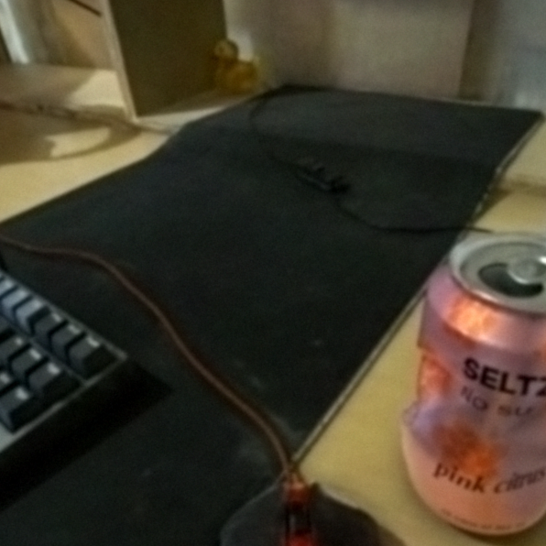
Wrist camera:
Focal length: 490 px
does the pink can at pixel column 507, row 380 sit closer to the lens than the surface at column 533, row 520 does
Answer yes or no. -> Yes.
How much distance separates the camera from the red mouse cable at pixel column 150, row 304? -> 13.9 inches.
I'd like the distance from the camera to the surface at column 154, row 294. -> 14.8 inches.
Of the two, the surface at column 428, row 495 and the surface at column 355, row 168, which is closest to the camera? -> The surface at column 428, row 495.
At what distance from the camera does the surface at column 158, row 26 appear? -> 29.1 inches.
